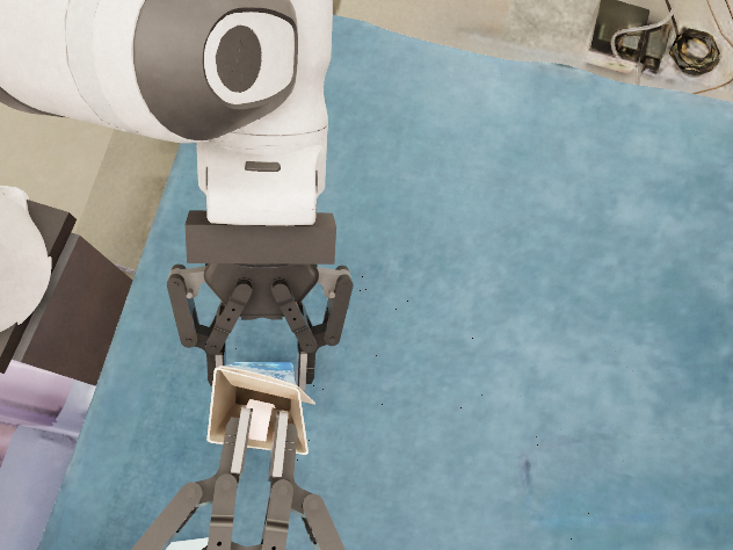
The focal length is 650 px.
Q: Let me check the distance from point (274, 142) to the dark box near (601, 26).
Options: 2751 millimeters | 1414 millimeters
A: 1414 millimeters
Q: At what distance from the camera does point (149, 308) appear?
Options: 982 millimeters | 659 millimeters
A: 659 millimeters
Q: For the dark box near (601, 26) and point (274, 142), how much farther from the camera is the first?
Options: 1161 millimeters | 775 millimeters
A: 1161 millimeters
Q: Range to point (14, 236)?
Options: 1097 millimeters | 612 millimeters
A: 612 millimeters
